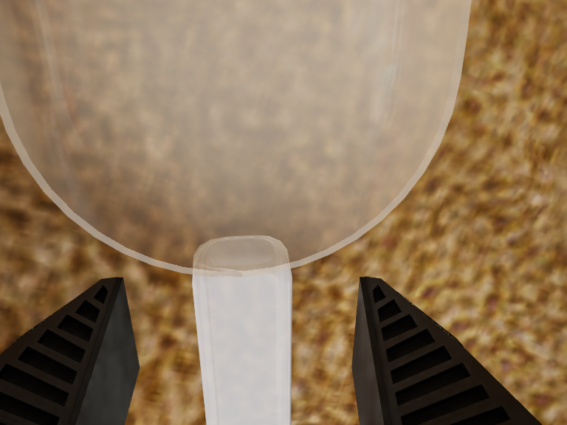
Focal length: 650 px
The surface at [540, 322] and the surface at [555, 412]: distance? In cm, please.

3 cm

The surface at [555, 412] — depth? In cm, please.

19 cm

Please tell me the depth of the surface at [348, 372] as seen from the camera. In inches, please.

7 in

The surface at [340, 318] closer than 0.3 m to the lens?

yes

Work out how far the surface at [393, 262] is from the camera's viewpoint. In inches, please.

7 in

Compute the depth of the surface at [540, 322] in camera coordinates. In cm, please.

18 cm

